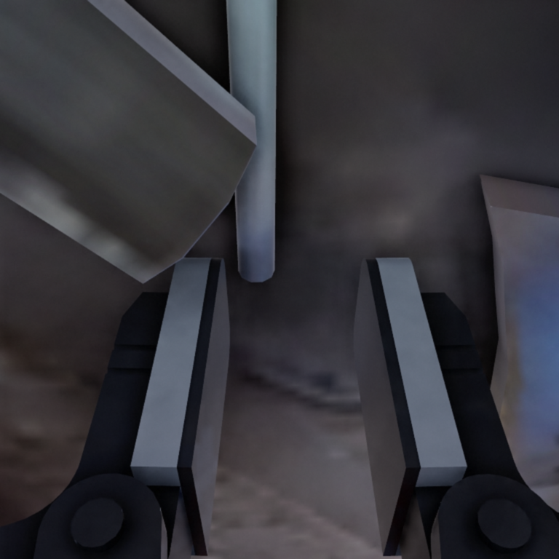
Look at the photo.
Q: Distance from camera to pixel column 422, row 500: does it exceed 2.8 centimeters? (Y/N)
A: Y.
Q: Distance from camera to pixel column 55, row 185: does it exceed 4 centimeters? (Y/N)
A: Y.
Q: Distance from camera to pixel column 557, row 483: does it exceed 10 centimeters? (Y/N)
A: Y.
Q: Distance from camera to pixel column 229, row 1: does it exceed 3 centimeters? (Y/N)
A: Y.
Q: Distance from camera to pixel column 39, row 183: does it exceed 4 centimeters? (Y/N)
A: Y.
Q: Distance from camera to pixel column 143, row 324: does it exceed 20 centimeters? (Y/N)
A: N.
